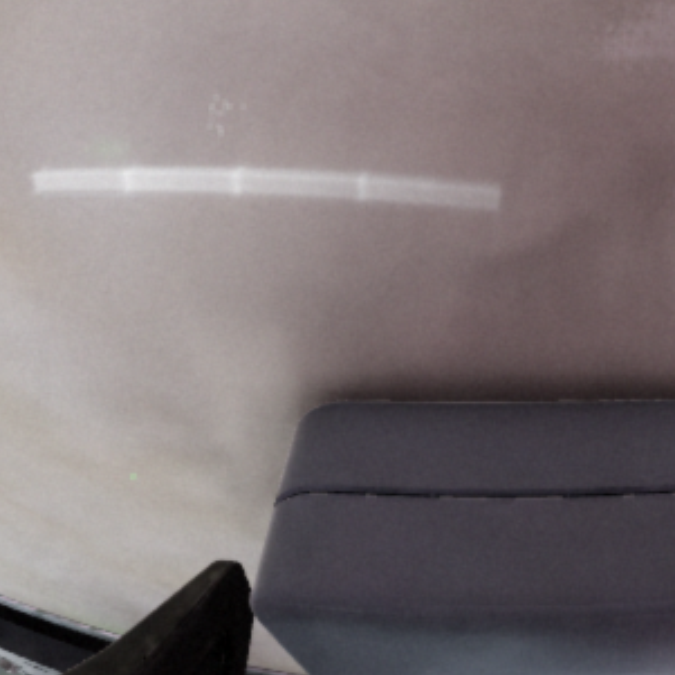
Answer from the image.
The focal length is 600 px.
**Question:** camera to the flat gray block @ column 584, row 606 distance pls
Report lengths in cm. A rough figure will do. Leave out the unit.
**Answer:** 5

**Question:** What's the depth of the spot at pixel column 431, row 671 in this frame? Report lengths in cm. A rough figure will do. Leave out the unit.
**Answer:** 7

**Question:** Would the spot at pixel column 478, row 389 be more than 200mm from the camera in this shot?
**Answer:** Nope

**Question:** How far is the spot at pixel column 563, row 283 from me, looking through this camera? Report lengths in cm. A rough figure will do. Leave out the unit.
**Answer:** 7

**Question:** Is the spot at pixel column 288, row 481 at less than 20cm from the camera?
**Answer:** Yep

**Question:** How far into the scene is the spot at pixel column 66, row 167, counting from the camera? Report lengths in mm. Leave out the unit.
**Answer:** 68

